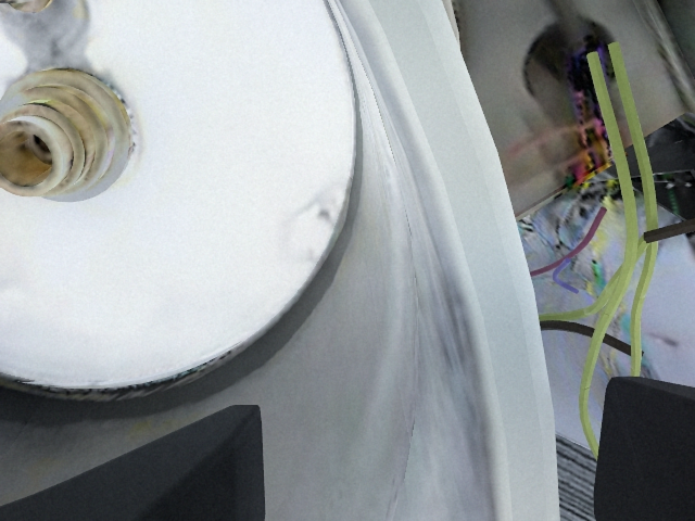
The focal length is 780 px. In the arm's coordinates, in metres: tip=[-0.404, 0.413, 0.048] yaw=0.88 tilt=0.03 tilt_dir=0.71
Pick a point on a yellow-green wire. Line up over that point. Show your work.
Yellow-green wire: at (619, 76)
Spot straight below the gripper: (424, 431)
Error right in the image: about 0.074 m
Error up in the image: about 0.019 m
Image right, in the arm's axes = (cos(yaw), sin(yaw)) = (cos(0.88), sin(0.88)) = (0.637, 0.771)
Image up, in the arm's axes = (-sin(yaw), cos(yaw)) = (-0.771, 0.637)
Move = error right * image right + error up * image up = 0.074 * (0.637, 0.771) + 0.019 * (-0.771, 0.637) = (0.032, 0.069) m
Target = tip + move = (-0.404, 0.413) + (0.032, 0.069) = (-0.372, 0.482) m
Distance to move = sqrt(0.032^2 + 0.069^2) = 0.076 m
Already lined up (within 0.02 m)? 0.076 >= 0.02, so no
